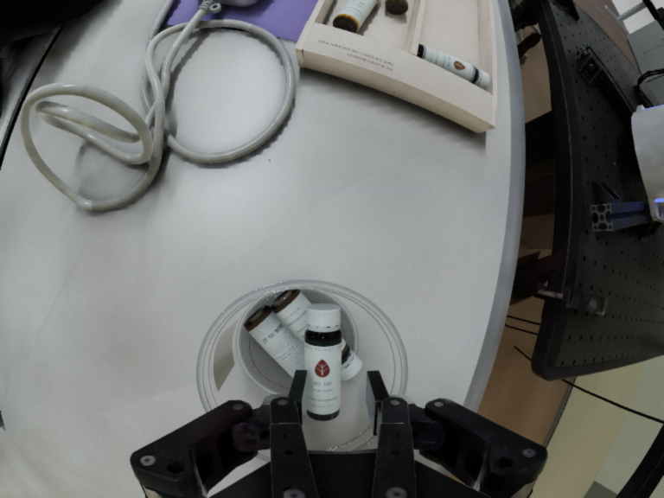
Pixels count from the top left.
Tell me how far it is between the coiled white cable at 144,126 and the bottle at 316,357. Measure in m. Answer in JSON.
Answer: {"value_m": 0.181}
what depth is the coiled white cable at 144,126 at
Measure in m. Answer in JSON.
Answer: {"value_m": 0.142}
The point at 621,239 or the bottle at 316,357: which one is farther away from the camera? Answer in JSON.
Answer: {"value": "point at 621,239"}
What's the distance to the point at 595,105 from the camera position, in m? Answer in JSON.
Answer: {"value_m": 0.244}
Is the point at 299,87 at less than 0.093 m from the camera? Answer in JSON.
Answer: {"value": false}
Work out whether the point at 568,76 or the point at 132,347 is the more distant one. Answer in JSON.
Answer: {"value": "point at 568,76"}
